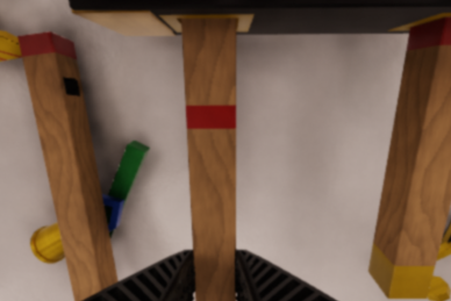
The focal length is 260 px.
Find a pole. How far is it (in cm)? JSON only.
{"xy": [214, 126], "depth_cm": 6.7}
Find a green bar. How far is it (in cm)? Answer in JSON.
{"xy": [116, 190], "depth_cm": 14.4}
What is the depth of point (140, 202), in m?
0.155
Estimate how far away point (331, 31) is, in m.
0.078
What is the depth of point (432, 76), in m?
0.065
